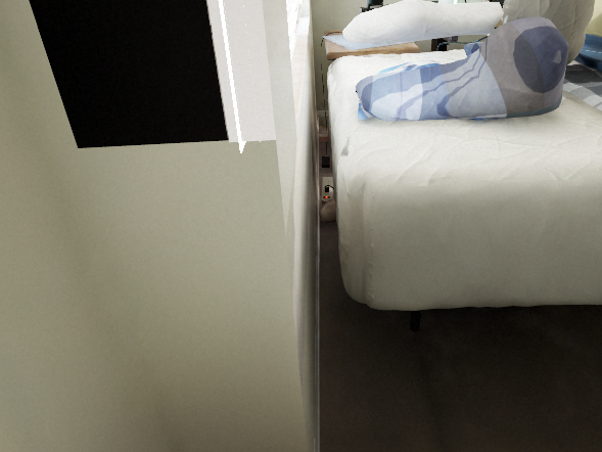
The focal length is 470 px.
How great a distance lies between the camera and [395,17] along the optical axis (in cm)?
120.7

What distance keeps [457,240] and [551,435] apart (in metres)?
0.591

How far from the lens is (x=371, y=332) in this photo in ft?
4.872

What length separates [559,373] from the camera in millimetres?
1297

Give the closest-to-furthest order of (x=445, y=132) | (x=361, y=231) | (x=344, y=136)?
(x=361, y=231) < (x=445, y=132) < (x=344, y=136)

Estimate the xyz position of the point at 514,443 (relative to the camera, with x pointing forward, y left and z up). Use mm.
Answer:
(1131, -519, -527)

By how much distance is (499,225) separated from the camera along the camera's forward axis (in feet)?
3.088

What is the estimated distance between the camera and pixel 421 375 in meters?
1.325

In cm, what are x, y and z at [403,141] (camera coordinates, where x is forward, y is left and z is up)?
(107.8, -23.7, 19.5)

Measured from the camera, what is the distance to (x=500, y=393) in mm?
1257

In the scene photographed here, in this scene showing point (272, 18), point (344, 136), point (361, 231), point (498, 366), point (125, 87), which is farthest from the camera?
point (498, 366)

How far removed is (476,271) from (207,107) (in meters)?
0.653

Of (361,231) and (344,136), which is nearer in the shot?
(361,231)

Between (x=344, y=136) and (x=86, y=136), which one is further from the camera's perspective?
(x=344, y=136)

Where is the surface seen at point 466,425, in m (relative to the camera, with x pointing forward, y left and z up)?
(1.180, -0.420, -0.505)

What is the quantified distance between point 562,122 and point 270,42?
2.878 ft

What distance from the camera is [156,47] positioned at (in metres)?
0.840

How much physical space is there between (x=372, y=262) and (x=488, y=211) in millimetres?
257

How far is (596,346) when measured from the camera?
137.3cm

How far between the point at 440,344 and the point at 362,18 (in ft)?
3.183

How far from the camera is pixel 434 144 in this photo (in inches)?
41.01

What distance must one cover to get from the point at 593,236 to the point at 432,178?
354 mm
